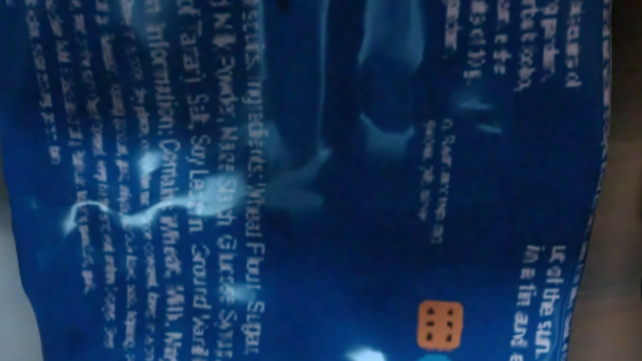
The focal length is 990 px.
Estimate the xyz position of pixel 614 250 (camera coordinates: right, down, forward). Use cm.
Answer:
(3.6, 0.9, 12.0)

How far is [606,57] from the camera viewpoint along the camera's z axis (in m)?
0.091

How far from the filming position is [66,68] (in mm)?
90

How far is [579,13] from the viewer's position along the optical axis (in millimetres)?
88

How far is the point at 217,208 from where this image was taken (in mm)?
100

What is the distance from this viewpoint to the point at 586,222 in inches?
3.84

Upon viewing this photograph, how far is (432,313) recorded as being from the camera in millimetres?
99

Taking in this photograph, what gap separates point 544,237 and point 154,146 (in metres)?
0.039

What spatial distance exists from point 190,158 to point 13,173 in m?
0.018

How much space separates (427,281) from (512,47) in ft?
0.083

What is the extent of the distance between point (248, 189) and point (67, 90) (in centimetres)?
2.0

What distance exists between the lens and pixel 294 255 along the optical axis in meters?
0.100

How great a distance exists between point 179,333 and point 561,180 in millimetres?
42

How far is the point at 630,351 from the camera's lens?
126mm

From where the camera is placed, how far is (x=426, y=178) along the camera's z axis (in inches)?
3.76

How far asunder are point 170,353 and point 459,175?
36 mm

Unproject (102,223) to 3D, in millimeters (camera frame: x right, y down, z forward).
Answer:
(-23, 4, 102)

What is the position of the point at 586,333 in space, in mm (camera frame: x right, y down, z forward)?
(34, 19, 125)
